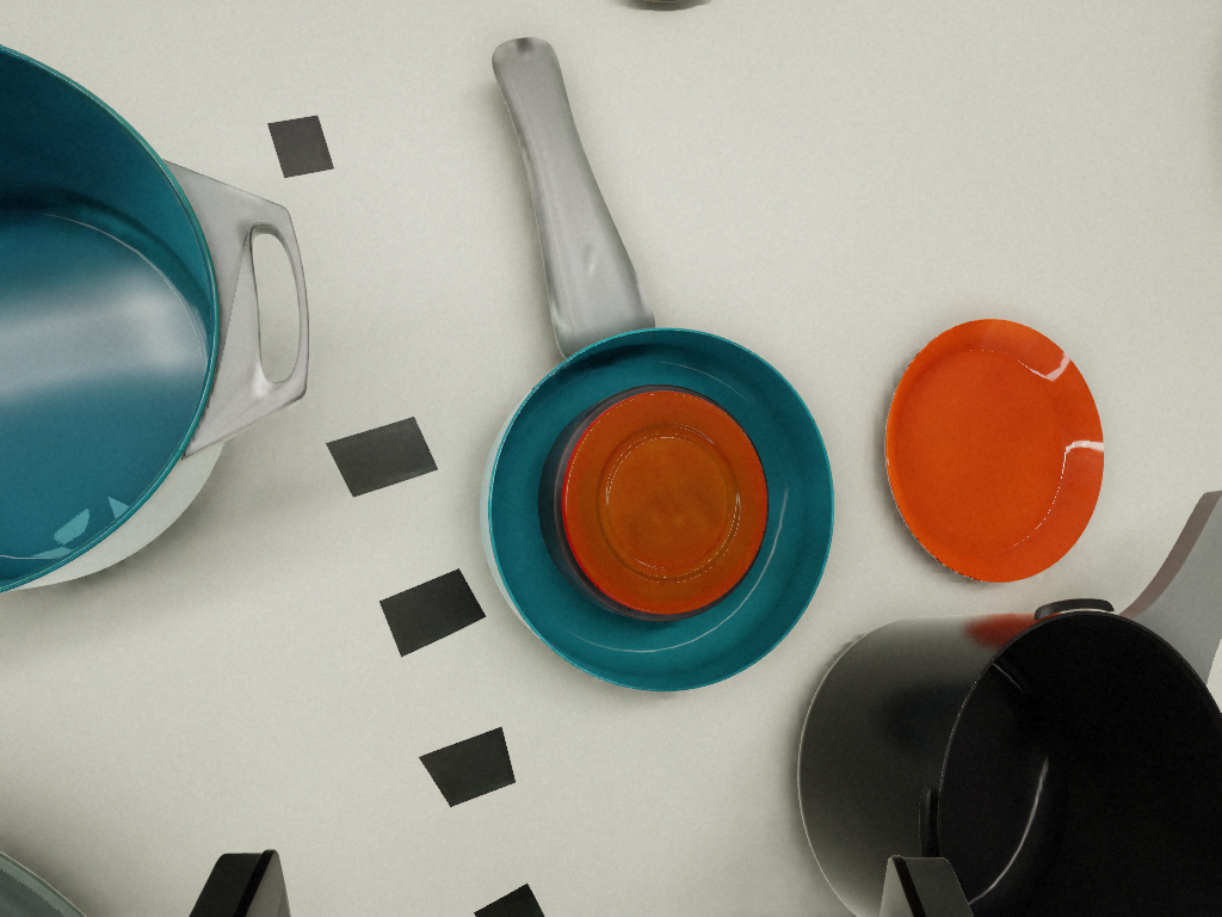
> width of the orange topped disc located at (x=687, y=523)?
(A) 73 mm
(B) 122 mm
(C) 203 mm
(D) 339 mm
(A) 73 mm
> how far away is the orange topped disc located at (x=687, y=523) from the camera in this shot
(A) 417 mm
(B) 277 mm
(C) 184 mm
(B) 277 mm
